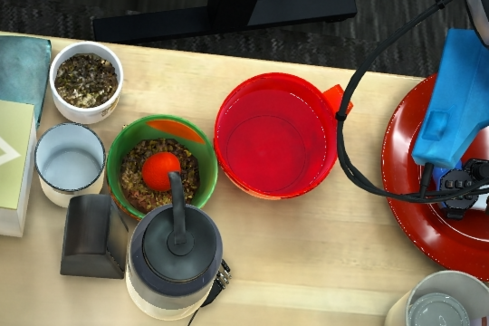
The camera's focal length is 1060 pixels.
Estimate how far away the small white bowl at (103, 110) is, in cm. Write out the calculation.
Real size ~ 9.4 cm
Opposite edges: (86, 40), (86, 124)
Size in the image = 124 - 40 = 84 px
Distance = focal length * real size / size in the image = 1060 * 9.4 / 84 = 118.6 cm
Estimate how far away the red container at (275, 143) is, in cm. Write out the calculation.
Real size ~ 14.4 cm
Opposite edges: (270, 199), (282, 72)
Size in the image = sqrt((282 - 270)**2 + (199 - 72)**2) = 128 px
Distance = focal length * real size / size in the image = 1060 * 14.4 / 128 = 119.2 cm
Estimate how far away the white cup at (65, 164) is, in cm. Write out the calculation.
Real size ~ 7.5 cm
Opposite edges: (38, 173), (104, 153)
Size in the image = sqrt((104 - 38)**2 + (173 - 153)**2) = 69 px
Distance = focal length * real size / size in the image = 1060 * 7.5 / 69 = 115.2 cm
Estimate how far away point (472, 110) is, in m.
0.97
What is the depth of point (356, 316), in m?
1.19
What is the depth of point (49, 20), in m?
2.29
